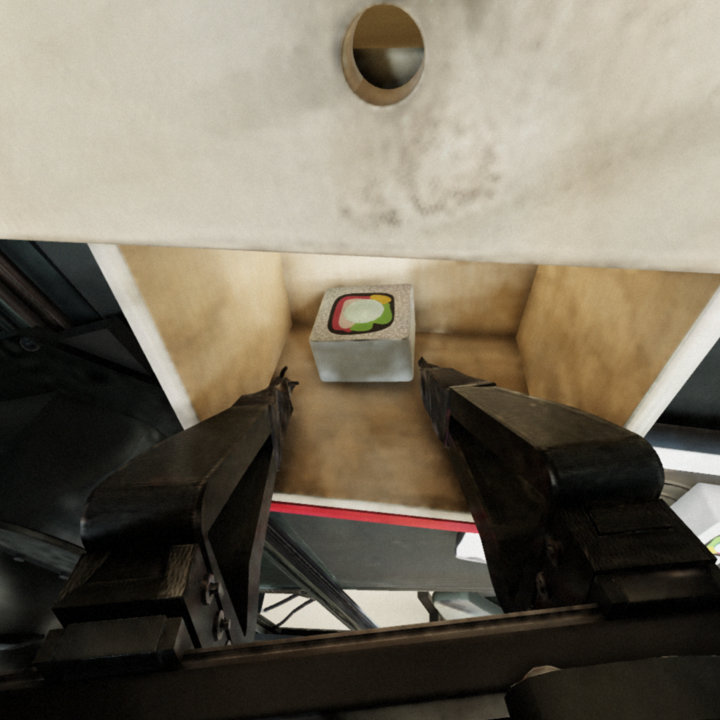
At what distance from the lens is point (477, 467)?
0.117 meters

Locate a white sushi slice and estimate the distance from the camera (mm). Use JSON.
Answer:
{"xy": [346, 324], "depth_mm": 156}

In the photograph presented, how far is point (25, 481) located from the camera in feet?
0.663

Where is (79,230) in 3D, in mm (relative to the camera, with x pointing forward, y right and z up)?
(60, -41, 19)

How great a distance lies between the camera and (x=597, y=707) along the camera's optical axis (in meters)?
0.040

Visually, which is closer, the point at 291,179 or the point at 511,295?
the point at 291,179

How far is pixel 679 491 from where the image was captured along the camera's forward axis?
0.691 feet

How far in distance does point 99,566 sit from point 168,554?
0.010 metres

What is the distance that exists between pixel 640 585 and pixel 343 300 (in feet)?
0.427

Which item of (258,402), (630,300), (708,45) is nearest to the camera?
(708,45)

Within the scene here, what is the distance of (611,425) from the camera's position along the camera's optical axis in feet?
0.272

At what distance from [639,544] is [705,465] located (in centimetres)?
17.4

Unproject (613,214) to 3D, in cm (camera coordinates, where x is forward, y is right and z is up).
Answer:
(5.0, 3.0, 1.7)

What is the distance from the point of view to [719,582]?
0.062 m

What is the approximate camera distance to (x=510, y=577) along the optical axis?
0.100m

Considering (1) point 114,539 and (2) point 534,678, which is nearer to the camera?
(2) point 534,678

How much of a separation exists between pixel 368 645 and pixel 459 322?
141 mm

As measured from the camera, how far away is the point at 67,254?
0.650 ft
